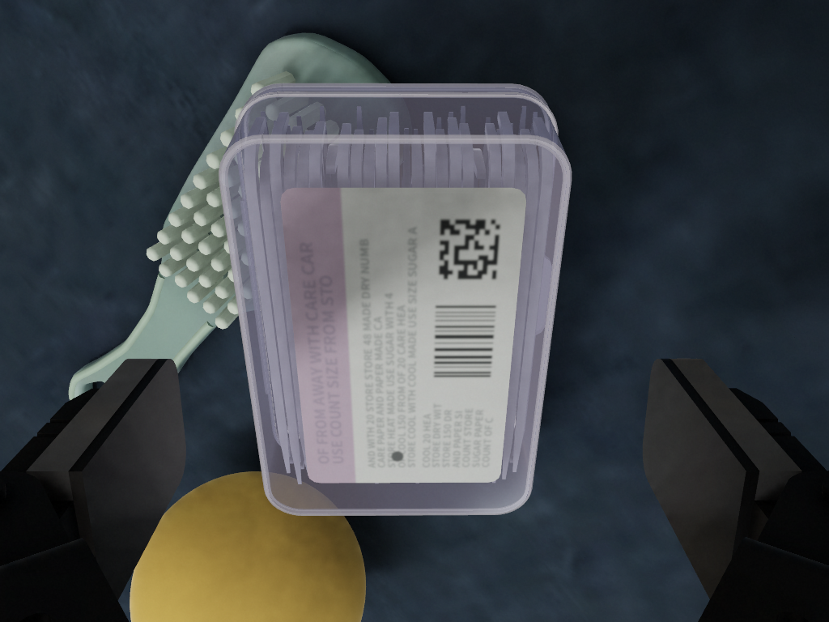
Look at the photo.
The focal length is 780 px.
The gap from the gripper tips to the clear plastic box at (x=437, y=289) is around 2 centimeters.
Depth-wise, along the approach, the spot at (x=414, y=252) lies in front of the fingers by 1 centimeter.
Of the spot at (x=584, y=351) and the spot at (x=474, y=426), the manipulator's fingertips sit nearer to the spot at (x=474, y=426).
